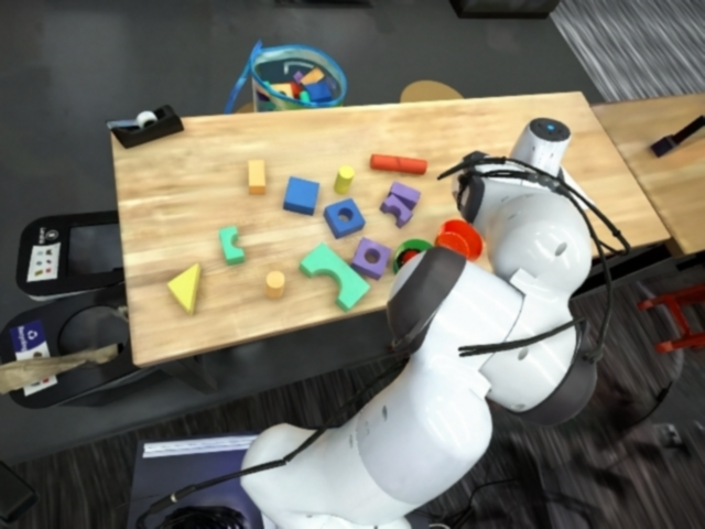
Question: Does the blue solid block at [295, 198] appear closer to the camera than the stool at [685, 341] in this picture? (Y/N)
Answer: Y

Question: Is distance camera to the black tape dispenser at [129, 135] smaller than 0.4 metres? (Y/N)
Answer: N

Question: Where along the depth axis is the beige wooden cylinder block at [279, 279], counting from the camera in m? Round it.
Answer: 0.8

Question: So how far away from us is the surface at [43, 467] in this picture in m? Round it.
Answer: 1.4

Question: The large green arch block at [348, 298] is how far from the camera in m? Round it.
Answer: 0.8

